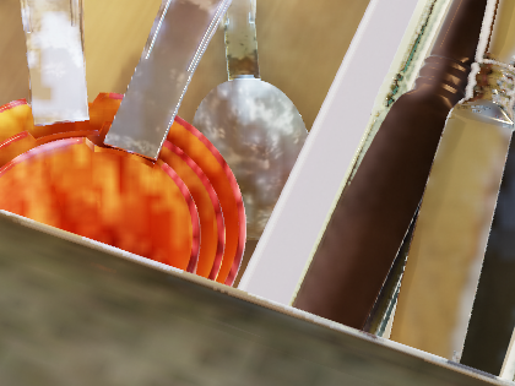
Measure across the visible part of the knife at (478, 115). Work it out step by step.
Real size: about 1.8 cm
Edge pixels: (451, 109), (513, 124)
Apparent size = sqrt((513 - 451)^2 + (124 - 109)^2) = 64 px
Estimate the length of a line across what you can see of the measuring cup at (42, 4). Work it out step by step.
Real size: about 1.5 cm
Edge pixels: (20, 7), (78, 0)
Apparent size = sqrt((78 - 20)^2 + (7 - 0)^2) = 58 px
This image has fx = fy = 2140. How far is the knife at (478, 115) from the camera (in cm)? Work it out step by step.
Depth = focal length * real size / apparent size = 2140 * 1.8 / 64 = 60.2 cm
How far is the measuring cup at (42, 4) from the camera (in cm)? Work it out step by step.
Depth = focal length * real size / apparent size = 2140 * 1.5 / 58 = 55.3 cm
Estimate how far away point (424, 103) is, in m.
0.592
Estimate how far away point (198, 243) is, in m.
0.528
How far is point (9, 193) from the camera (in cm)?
54.7
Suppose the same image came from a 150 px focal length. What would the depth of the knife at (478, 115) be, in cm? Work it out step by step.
Depth = focal length * real size / apparent size = 150 * 1.8 / 64 = 4.2 cm
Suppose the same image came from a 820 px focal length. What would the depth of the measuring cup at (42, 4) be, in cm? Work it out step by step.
Depth = focal length * real size / apparent size = 820 * 1.5 / 58 = 21.2 cm
